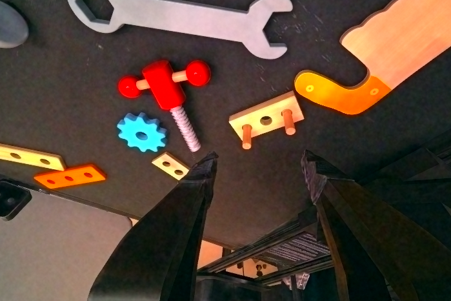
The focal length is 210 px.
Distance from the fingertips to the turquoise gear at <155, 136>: 149 mm.
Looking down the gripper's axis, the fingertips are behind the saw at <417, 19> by 78 mm.
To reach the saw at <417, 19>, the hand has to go right.
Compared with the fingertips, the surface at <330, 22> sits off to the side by 56 mm right.
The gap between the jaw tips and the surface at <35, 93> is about 246 mm.
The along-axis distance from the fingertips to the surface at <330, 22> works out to 87 mm.
